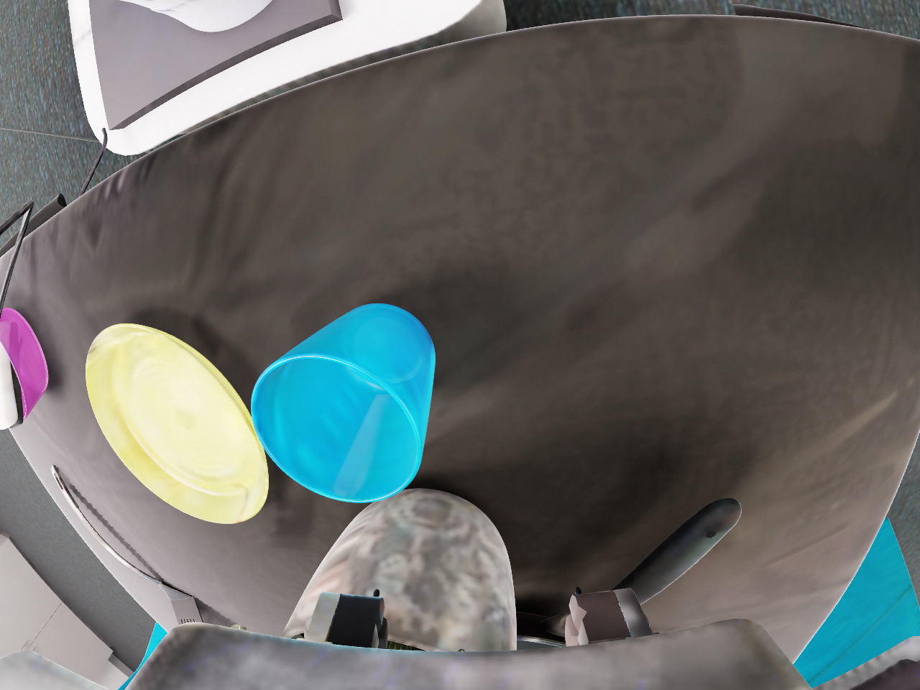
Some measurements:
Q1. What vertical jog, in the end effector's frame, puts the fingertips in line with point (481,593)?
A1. 8.8cm down

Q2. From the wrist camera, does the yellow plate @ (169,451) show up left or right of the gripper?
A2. left

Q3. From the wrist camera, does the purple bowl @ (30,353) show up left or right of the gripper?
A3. left

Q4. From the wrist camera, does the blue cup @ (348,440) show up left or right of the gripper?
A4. left

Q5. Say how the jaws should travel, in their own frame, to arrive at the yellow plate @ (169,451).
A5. 25.0cm left, 8.0cm down, 21.7cm forward

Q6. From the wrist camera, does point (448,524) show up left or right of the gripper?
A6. left

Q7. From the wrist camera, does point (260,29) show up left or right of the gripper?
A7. left

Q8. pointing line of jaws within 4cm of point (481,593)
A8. no

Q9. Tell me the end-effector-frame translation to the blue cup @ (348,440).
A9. 6.1cm left, 1.5cm down, 12.8cm forward

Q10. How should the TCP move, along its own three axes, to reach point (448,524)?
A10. 1.1cm left, 7.2cm down, 13.6cm forward

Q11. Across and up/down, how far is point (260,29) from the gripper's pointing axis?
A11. 16.4cm left, 26.4cm up

